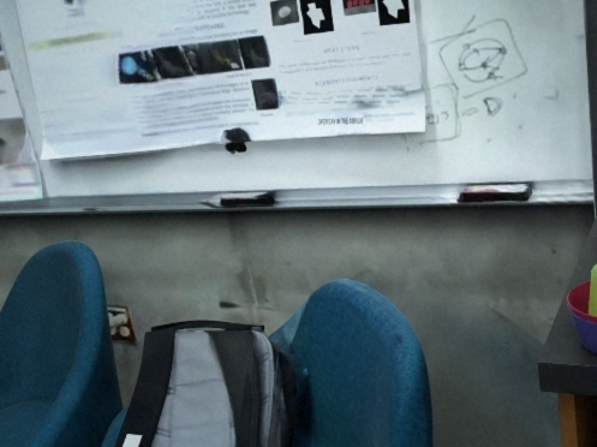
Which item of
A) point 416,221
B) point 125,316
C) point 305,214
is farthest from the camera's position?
point 125,316

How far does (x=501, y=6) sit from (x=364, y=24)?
10.82 inches

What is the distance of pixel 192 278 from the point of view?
2.154 meters

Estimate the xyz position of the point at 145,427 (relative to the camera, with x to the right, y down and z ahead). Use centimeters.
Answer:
(-26.0, 34.8, 139.5)

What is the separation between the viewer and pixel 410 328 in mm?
1237

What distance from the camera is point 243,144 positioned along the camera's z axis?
6.225ft

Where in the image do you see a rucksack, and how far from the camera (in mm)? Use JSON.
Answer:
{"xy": [234, 405], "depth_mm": 1377}

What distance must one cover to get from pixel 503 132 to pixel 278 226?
0.608 metres

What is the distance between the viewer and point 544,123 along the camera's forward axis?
159.0cm

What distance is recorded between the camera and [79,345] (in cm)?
163.6

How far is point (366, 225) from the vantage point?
1867 millimetres

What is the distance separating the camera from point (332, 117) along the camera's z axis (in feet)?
5.785

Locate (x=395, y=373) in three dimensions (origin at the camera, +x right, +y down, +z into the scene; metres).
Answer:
(0.138, 0.212, 1.149)

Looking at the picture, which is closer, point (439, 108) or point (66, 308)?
point (439, 108)

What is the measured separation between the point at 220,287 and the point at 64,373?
0.435 metres

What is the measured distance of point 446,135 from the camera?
5.538ft

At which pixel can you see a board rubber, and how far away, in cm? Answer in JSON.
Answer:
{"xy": [496, 196], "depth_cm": 162.3}

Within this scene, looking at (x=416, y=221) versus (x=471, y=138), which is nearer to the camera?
(x=471, y=138)

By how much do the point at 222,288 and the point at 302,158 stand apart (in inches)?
18.14
